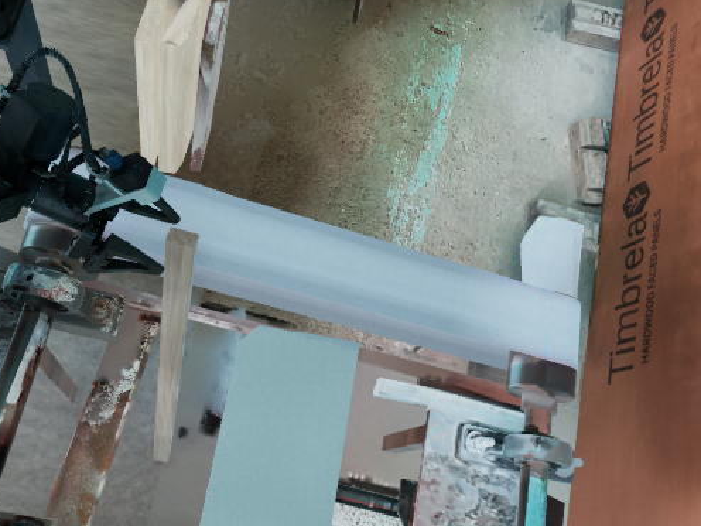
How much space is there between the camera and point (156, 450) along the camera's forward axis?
1.485 m

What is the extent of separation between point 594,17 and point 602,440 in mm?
1399

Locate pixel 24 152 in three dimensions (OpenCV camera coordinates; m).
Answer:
(-0.320, -0.109, 0.655)

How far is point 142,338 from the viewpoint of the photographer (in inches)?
37.87

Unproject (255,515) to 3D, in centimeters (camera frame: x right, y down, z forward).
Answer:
(-12.8, 33.7, 91.2)

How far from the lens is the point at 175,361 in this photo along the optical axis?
41.45 inches

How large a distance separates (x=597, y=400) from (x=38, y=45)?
148.5cm

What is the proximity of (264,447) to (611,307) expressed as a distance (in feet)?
3.953

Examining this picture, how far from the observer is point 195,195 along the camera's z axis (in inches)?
34.57

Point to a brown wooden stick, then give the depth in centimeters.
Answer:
(177, 243), 76.8 centimeters

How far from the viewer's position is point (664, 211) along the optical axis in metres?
1.747

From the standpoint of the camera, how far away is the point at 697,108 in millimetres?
1760

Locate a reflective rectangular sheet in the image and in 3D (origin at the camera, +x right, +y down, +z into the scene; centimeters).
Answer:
(286, 489), at (-8.8, 30.9, 93.1)

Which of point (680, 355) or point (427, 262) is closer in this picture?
point (427, 262)

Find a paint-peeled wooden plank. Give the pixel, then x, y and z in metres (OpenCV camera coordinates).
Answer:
(204, 116), at (-0.335, -0.335, 1.546)

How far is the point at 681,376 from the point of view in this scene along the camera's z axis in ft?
4.940

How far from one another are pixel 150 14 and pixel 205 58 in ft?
0.472

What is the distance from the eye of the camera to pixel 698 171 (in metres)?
1.674

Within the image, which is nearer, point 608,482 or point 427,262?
point 427,262

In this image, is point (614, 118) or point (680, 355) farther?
point (614, 118)
